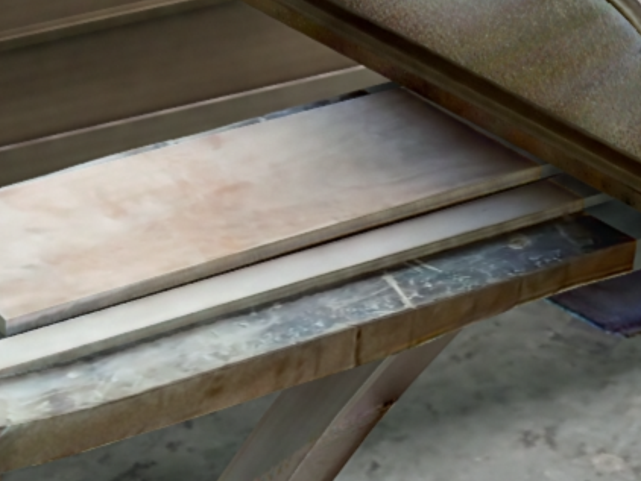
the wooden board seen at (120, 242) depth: 10.0 ft
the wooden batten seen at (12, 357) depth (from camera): 9.6 ft
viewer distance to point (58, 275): 9.8 ft
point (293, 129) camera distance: 10.4 ft
